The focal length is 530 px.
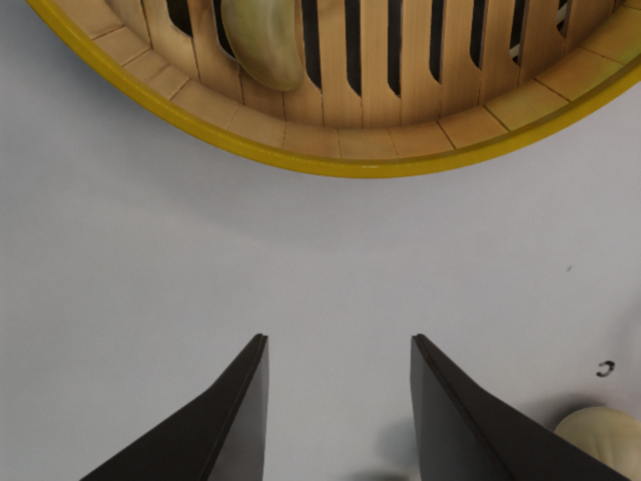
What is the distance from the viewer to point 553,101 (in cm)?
16.2

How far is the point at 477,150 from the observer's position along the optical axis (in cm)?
15.5

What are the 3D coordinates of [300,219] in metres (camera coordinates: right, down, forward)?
(-0.009, -0.009, 0.239)

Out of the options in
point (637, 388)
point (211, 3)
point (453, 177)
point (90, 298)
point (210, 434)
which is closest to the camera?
point (210, 434)

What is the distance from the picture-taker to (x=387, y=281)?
256 millimetres

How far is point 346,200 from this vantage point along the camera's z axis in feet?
0.770

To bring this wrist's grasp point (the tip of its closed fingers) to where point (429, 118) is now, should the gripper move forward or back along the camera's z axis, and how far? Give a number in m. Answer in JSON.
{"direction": "forward", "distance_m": 0.072}

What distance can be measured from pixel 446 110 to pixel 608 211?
0.343 ft

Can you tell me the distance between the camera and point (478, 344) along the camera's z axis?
27.6cm

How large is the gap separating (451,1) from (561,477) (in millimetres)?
151

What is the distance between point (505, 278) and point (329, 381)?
10.9 centimetres

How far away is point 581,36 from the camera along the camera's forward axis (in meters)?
0.176

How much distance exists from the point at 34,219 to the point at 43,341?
0.072m

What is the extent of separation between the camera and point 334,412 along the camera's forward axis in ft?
0.985

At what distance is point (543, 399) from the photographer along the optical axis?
0.972ft

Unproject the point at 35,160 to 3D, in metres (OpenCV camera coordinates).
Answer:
(-0.122, -0.034, 0.224)

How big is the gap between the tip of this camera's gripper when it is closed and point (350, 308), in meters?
0.147

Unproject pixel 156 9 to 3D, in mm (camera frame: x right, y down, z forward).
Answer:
(-53, -75, 171)

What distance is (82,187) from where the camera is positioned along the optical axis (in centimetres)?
23.1

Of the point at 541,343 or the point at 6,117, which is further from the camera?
the point at 541,343

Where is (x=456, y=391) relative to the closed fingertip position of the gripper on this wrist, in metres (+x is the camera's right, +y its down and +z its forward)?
(0.018, -0.002, -0.030)

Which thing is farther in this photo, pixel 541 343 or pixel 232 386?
pixel 541 343

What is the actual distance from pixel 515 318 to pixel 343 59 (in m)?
0.163

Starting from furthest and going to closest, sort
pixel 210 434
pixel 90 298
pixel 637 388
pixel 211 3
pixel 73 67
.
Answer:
pixel 637 388 → pixel 90 298 → pixel 73 67 → pixel 211 3 → pixel 210 434

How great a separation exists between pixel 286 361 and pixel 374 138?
14.5 cm

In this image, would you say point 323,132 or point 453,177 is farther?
point 453,177

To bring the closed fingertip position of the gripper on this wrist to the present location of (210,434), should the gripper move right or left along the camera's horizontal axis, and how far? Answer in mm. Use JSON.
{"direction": "left", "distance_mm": 20}
